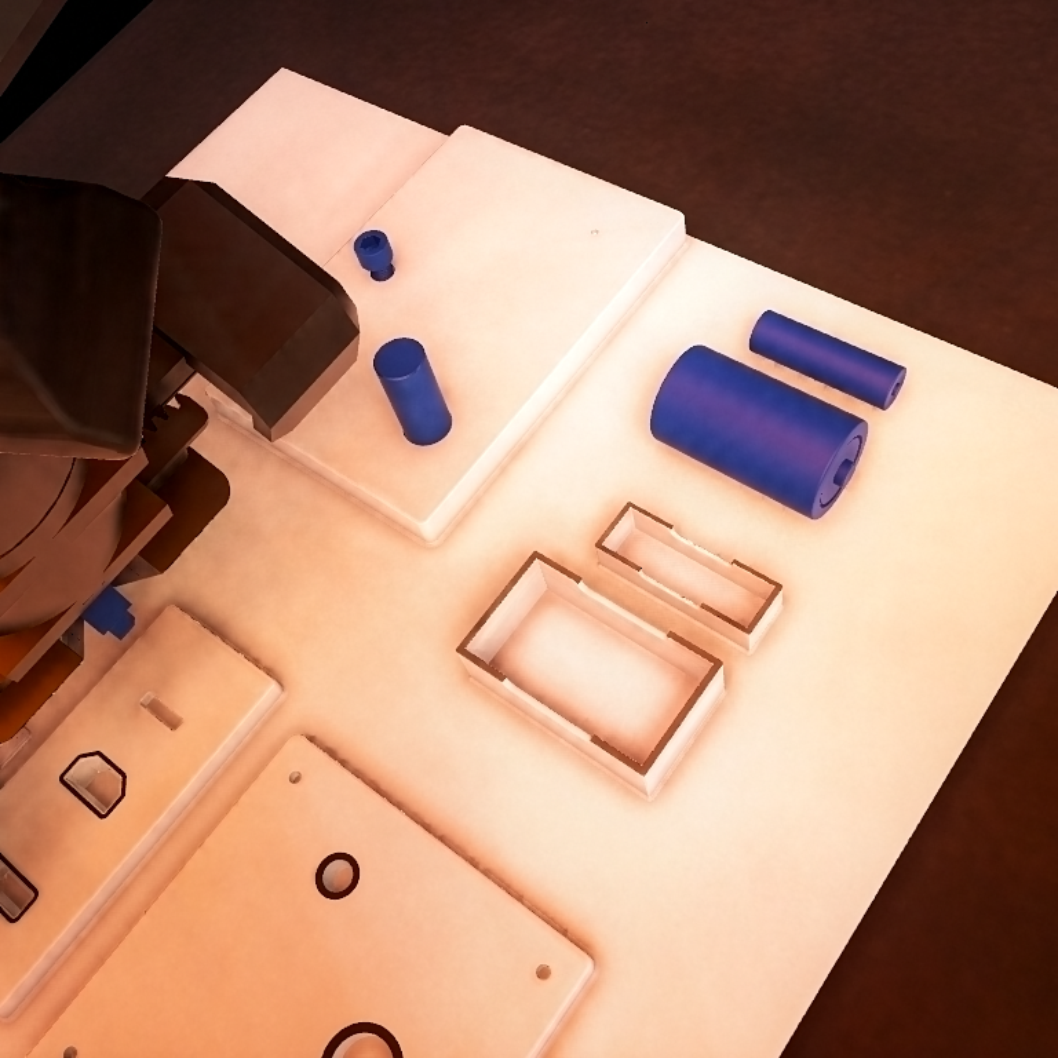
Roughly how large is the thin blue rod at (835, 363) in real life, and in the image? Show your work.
Physical size ~ 5.1 cm
Edge pixels: (753, 328), (899, 390)
Apparent size = sqrt((899 - 753)**2 + (390 - 328)**2) = 159 px
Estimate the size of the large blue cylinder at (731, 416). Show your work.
Physical size ~ 6.3 cm
Edge pixels: (662, 382), (851, 476)
Apparent size = sqrt((851 - 662)**2 + (476 - 382)**2) = 211 px
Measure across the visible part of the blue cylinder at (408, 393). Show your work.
Physical size ~ 1.6 cm
Edge pixels: (390, 402), (436, 380)
Apparent size = sqrt((436 - 390)**2 + (402 - 380)**2) = 51 px
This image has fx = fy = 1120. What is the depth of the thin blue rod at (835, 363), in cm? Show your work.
Distance = focal length * physical size / apparent size = 1120 * 5.1 / 159 = 35.9 cm
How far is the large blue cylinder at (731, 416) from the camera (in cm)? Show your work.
Distance = focal length * physical size / apparent size = 1120 * 6.3 / 211 = 33.4 cm
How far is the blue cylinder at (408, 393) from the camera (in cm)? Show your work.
Distance = focal length * physical size / apparent size = 1120 * 1.6 / 51 = 35.1 cm
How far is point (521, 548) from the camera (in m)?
0.36
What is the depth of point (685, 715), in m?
0.30
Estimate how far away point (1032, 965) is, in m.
0.28
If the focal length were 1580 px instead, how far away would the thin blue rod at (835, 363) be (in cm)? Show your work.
Distance = focal length * physical size / apparent size = 1580 * 5.1 / 159 = 50.7 cm
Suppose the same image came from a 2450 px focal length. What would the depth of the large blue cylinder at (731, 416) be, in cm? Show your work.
Distance = focal length * physical size / apparent size = 2450 * 6.3 / 211 = 73.2 cm
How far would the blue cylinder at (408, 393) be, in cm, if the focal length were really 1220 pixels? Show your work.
Distance = focal length * physical size / apparent size = 1220 * 1.6 / 51 = 38.3 cm
